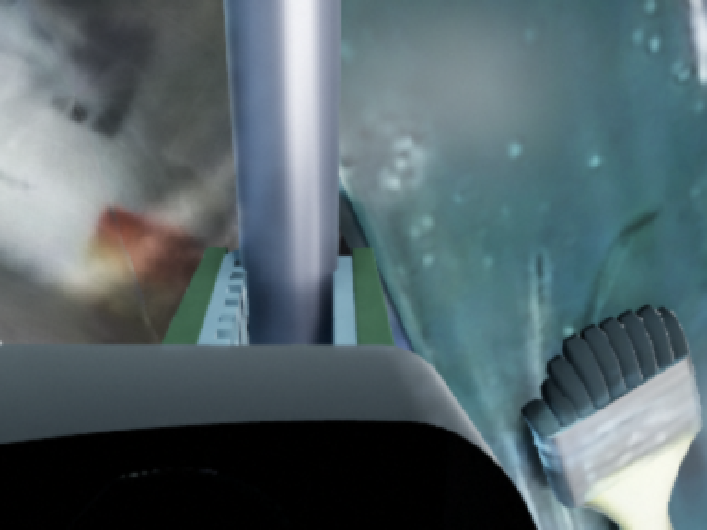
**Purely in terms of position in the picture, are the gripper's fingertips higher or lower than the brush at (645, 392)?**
Higher

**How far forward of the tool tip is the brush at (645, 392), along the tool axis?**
Approx. 0.080 m

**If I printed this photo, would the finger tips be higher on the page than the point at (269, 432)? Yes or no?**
Yes

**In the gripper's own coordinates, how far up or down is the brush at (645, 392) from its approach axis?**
0.082 m down

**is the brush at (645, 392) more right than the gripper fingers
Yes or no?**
Yes

